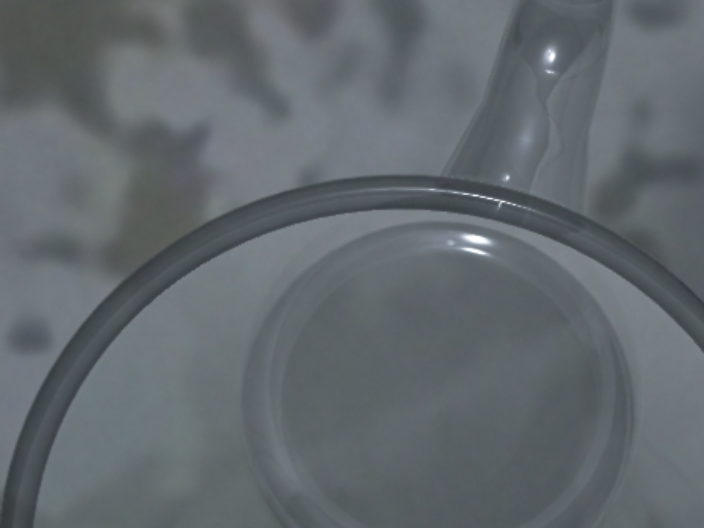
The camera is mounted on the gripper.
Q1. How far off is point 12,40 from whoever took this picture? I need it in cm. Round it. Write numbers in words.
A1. twenty-three centimetres

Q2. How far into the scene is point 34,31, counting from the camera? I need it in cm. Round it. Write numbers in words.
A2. twenty-three centimetres

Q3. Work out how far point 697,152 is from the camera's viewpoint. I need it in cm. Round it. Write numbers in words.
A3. twenty-three centimetres

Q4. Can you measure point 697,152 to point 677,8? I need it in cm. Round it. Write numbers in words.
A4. two centimetres

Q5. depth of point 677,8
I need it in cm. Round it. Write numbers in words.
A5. twenty-two centimetres

